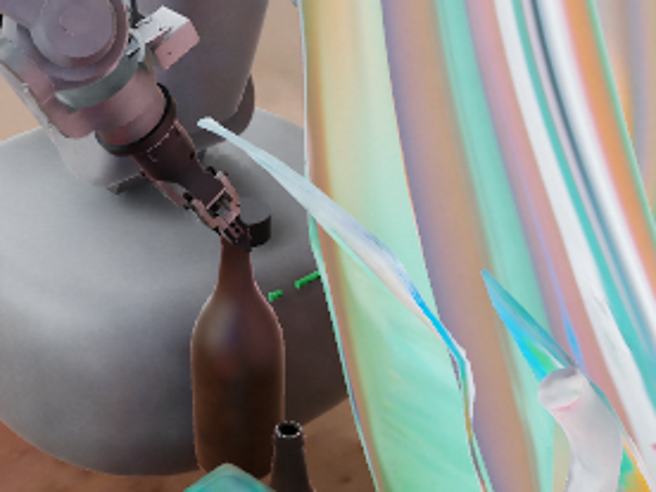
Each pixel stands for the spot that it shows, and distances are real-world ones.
Q: How far is point (82, 357) away from point (448, 101)?
A: 77.4 cm
Q: Estimate how far from the lens point (219, 84) is.
A: 136.3 cm
Q: What's the depth to point (82, 357)?
A: 130.7 cm
Q: dist point (578, 355) to point (219, 84)?
A: 75.1 cm
Q: Which of point (621, 169) and point (146, 286) is at the greater distance from the camera?
A: point (146, 286)
